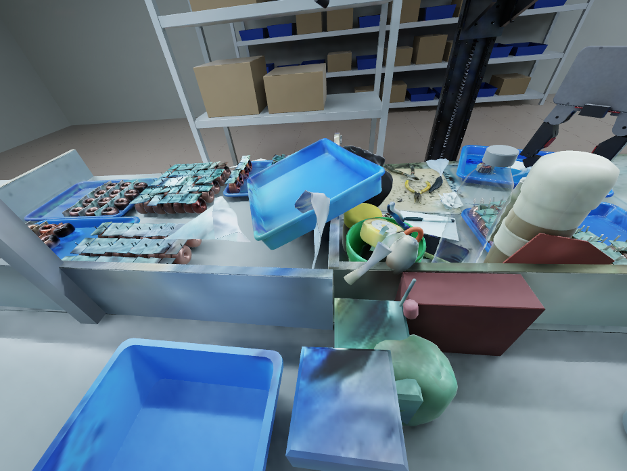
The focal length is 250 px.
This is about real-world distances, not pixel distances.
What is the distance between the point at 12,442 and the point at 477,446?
0.604 m

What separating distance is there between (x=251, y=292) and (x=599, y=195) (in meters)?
0.436

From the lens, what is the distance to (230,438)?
1.002ft

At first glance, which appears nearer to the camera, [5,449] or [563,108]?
[5,449]

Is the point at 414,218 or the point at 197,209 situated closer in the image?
the point at 414,218

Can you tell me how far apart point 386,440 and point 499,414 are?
0.703 ft

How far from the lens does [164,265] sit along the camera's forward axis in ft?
1.214

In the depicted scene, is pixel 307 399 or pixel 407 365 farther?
pixel 407 365

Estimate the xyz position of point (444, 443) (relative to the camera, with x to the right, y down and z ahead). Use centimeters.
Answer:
(15.5, 25.1, 30.0)

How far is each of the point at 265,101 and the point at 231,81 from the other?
312 mm

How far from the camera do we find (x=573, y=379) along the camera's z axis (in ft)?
1.146

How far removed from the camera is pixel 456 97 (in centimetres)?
115.7

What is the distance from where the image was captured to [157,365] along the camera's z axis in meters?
0.346

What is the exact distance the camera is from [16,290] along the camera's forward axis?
0.443 metres

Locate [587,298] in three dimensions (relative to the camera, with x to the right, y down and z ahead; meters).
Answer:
(0.384, 0.089, 0.368)

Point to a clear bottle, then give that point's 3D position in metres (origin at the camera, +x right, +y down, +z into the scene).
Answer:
[494, 183], at (0.208, -0.059, 0.301)

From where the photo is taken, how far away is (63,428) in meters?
0.252

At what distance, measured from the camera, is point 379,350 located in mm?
272
